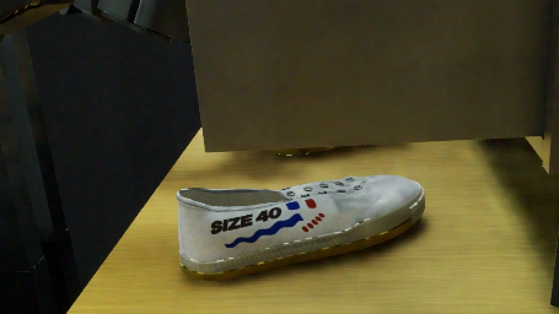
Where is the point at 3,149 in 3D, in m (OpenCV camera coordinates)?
(-0.376, -0.011, 0.888)

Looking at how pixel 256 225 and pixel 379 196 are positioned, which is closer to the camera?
pixel 256 225

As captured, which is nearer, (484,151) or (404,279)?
(404,279)

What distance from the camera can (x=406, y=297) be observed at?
1.768 feet

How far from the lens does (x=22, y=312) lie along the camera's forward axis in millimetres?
971

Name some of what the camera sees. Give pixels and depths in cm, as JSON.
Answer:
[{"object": "white canvas sneaker", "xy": [220, 248], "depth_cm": 57.6}]

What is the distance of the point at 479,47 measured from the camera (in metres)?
0.455

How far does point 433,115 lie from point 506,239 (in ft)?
0.679

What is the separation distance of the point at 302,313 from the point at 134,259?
0.642 feet

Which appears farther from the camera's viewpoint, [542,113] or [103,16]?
[103,16]

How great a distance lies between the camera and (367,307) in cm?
52.9

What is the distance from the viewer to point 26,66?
0.967 m

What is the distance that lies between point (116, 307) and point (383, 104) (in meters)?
0.282

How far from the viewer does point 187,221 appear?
0.577 metres

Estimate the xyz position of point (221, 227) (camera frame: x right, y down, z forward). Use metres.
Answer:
(-0.051, 0.062, 0.576)

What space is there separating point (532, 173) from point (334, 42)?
0.406 meters

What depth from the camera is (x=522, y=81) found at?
0.461 metres

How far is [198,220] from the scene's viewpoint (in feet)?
1.886
